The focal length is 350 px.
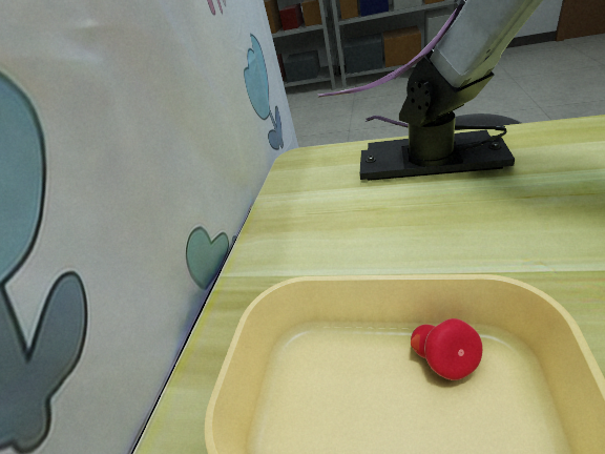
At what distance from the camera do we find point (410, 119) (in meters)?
0.46

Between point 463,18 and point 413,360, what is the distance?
0.34 metres

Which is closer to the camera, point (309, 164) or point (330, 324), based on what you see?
point (330, 324)

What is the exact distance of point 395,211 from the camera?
0.45 metres

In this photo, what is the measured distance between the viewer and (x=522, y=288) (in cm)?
25.4

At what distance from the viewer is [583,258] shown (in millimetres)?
333

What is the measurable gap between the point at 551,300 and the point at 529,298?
0.59 inches

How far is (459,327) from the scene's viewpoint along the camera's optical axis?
0.26 metres

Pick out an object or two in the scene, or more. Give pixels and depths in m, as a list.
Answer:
- red duck (458, 350): 0.257 m

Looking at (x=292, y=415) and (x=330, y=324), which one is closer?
(x=292, y=415)

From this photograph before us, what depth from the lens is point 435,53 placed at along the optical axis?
0.39 meters

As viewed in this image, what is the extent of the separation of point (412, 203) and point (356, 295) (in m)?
0.20

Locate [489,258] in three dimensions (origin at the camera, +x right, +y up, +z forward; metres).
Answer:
(0.197, -0.033, 0.358)

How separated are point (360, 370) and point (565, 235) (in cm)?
26.4

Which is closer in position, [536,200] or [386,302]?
[386,302]

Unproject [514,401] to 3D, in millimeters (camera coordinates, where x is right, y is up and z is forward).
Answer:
(155, -127, 248)

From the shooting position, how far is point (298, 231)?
462mm

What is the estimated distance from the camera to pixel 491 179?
18.19 inches
